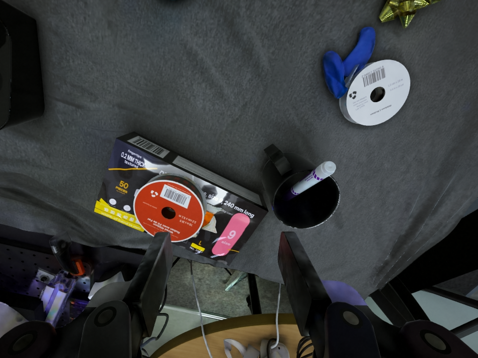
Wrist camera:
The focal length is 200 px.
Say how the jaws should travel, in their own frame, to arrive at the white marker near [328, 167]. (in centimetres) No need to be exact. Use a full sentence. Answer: Move the gripper 10 cm to the right, 1 cm up and 10 cm forward.
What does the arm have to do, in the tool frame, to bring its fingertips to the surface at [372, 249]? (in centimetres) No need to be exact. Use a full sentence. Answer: Shift 31 cm to the right, 21 cm down and 23 cm forward.
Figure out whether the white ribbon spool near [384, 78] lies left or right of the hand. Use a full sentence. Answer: For alignment with the white ribbon spool near [384, 78], the direction of travel is right.
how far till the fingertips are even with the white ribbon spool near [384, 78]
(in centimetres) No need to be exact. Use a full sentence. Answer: The approach-axis offset between the TCP and the white ribbon spool near [384, 78] is 21 cm.
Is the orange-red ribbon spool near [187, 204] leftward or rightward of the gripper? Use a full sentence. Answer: Relative to the end effector, the orange-red ribbon spool near [187, 204] falls on the left.
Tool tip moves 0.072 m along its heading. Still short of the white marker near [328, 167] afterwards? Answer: yep
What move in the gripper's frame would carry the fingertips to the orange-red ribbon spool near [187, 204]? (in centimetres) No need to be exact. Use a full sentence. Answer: Move the gripper 5 cm to the left, 6 cm down and 15 cm forward.
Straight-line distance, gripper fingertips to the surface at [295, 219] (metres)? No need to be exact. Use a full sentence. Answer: Measured from the fingertips, the surface at [295, 219] is 0.20 m away.
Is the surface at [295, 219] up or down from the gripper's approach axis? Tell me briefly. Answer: You'd move down.
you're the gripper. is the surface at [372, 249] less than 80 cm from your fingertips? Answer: yep
